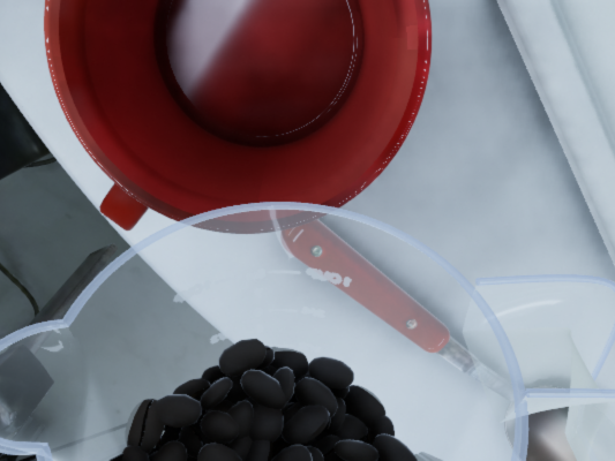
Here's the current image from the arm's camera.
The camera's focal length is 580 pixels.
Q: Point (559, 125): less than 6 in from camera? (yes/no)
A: No
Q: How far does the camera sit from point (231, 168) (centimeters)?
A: About 18.6 cm.
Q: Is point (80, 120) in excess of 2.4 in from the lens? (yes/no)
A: Yes
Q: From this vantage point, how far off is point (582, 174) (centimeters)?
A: Somewhere near 20.1 cm.
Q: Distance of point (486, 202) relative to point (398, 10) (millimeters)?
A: Somewhere around 116 mm.
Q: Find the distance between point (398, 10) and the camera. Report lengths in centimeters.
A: Around 13.9 cm.
